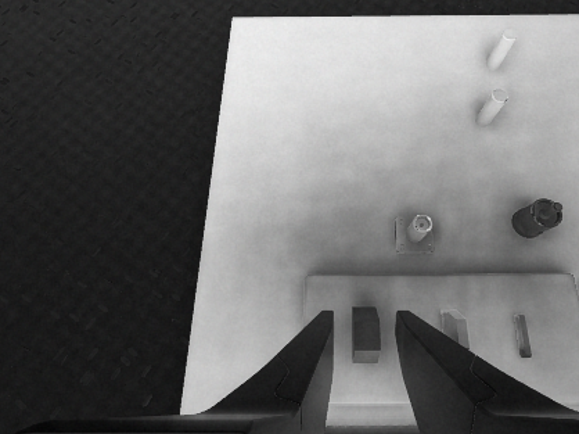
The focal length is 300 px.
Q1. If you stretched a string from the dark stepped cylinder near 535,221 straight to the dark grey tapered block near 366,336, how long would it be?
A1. Just about 8.9 cm.

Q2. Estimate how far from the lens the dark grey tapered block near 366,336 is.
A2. It's roughly 10.0 cm from the lens.

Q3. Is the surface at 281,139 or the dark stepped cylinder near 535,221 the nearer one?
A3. It's the dark stepped cylinder near 535,221.

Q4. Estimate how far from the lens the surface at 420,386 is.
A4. Somewhere near 7.1 cm.

